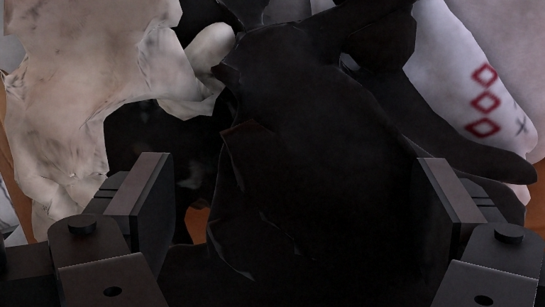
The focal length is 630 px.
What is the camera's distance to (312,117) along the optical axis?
165 mm

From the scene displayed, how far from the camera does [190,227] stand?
0.957 ft

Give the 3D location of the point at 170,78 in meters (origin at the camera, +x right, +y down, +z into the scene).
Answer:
(-0.027, -0.020, 0.168)

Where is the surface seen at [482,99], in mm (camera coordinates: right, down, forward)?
(63, -16, 188)

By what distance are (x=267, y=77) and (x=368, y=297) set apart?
0.06 meters

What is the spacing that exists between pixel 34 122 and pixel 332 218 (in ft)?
0.31

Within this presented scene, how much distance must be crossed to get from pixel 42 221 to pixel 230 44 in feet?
0.32

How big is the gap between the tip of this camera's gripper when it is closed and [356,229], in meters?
0.02

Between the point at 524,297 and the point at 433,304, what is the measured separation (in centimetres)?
1.3

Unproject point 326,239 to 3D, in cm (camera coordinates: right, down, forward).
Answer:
(1.4, 2.2, 16.0)

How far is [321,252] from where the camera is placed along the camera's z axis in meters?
0.16

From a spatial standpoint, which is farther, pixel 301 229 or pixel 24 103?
pixel 24 103

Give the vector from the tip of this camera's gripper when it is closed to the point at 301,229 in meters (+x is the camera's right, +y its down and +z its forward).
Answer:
(0.003, 0.009, 0.007)

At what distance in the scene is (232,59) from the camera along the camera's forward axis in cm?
16.8

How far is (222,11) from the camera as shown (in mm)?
186

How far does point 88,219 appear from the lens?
4.41 inches

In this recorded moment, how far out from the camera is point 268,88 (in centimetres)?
16.9

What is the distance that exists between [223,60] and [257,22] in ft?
0.12

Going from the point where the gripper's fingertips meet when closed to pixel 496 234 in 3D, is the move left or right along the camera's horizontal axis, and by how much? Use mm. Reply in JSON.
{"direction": "right", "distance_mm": 34}

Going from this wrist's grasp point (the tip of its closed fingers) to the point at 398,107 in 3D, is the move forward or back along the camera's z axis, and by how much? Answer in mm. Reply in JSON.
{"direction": "forward", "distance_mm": 38}

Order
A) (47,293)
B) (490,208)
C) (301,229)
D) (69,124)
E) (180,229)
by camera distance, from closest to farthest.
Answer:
(47,293)
(490,208)
(301,229)
(69,124)
(180,229)

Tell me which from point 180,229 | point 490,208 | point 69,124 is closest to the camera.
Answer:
point 490,208

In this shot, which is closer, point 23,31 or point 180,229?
point 23,31

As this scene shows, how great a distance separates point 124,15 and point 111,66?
0.056ft

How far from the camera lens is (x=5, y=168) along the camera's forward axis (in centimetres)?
23.7

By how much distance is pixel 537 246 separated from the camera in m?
0.11

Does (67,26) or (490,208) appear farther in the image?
(67,26)
